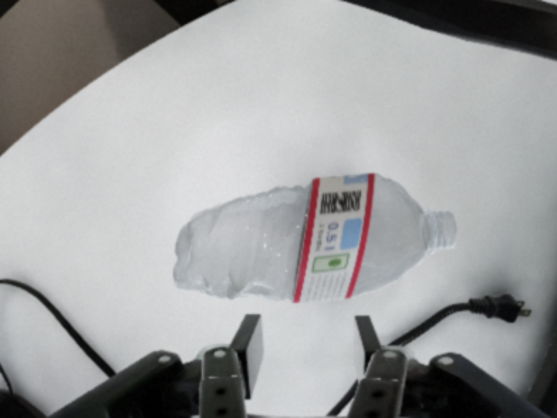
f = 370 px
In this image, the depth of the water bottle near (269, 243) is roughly 213mm.
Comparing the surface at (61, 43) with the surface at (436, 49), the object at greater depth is the surface at (61, 43).
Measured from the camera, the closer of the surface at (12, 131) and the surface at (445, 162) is the surface at (445, 162).
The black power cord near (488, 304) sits 237mm from the camera.
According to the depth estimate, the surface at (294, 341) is 272mm from the camera.
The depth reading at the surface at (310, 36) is 244mm.
